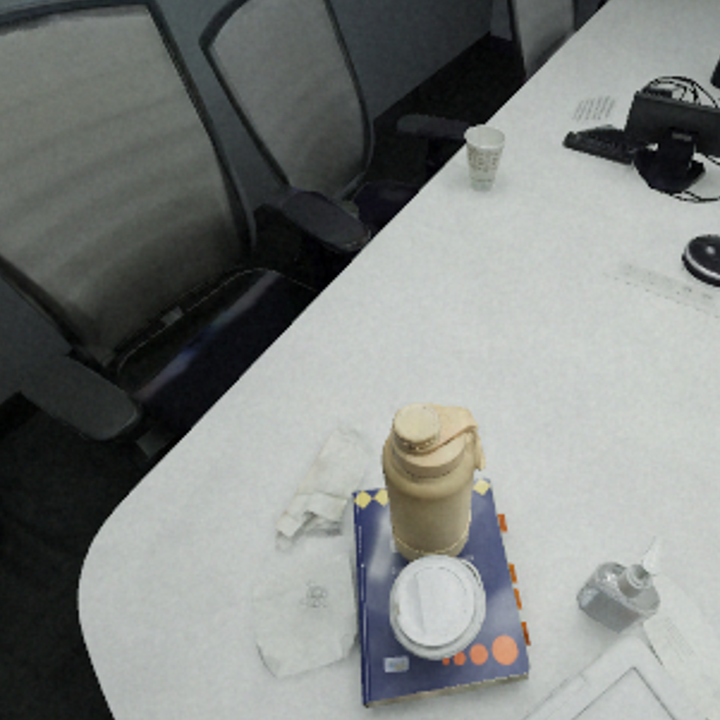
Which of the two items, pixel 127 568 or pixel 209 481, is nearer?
pixel 127 568

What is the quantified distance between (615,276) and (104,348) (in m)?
1.073

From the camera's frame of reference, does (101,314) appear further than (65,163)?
Yes

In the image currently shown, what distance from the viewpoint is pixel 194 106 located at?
1158 millimetres

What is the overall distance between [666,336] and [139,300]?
1.092 metres

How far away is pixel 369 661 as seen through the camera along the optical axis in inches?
21.53

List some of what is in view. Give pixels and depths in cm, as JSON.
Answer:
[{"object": "clear pump bottle", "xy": [627, 608], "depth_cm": 48.9}, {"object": "white storage box lid", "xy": [637, 709], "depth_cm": 41.4}, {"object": "tan water bottle", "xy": [429, 508], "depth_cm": 46.8}]

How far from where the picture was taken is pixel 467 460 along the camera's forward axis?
0.456m

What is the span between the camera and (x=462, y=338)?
884 mm

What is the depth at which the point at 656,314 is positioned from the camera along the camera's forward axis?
2.861ft

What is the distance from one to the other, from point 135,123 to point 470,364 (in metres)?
0.802

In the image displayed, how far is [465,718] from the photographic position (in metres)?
0.531

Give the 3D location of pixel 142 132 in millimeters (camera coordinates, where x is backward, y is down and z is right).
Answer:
(-1134, -434, -400)

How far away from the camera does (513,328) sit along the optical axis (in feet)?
2.906

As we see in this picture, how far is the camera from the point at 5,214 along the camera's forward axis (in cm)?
100.9

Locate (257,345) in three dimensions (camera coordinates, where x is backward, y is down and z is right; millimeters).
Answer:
(-1205, -26, -208)

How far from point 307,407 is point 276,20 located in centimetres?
102.8

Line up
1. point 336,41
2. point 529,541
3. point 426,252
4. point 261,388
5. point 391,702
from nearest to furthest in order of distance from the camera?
point 391,702 → point 529,541 → point 261,388 → point 426,252 → point 336,41
